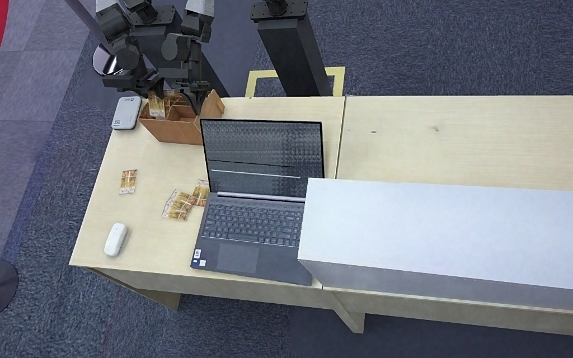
Q: The white mouse located at <111, 249> and pixel <395, 241>: which one is nearer to the camera?
A: pixel <395, 241>
Q: By how much does the camera's distance to the welcome card located at <131, 178> exceed its distance to pixel <108, 39>? Report lengths in metres.
A: 0.27
Q: the white rounded slab located at <128, 111> vs the dark gray laptop located at <231, 231>, which is further away
A: white rounded slab
Q: Can you tell me whether pixel <113, 39> or pixel <52, 313> is closer to the camera?
A: pixel <113, 39>
Q: How far away does pixel <197, 19> sit from the point where this was shot? Report lengths in metres.
A: 1.43
